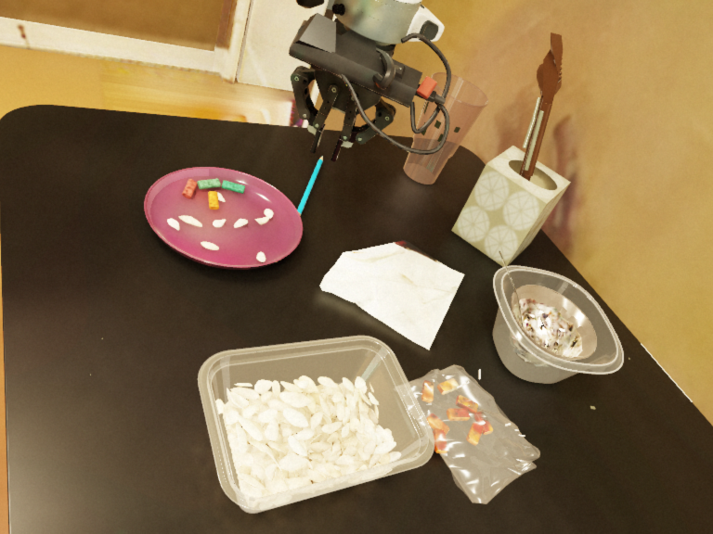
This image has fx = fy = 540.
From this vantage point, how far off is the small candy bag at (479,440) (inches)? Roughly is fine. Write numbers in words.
Twenty-one inches

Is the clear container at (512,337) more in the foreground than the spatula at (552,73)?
Yes

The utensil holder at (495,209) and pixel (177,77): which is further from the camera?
Pixel (177,77)

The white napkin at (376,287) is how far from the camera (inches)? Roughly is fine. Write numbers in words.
Twenty-seven inches

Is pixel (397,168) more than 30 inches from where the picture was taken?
Yes

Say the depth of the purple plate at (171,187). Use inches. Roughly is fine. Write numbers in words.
Twenty-seven inches

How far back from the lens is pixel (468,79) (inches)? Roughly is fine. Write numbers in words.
Forty-four inches

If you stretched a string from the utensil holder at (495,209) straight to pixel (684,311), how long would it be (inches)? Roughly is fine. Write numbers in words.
Twelve inches

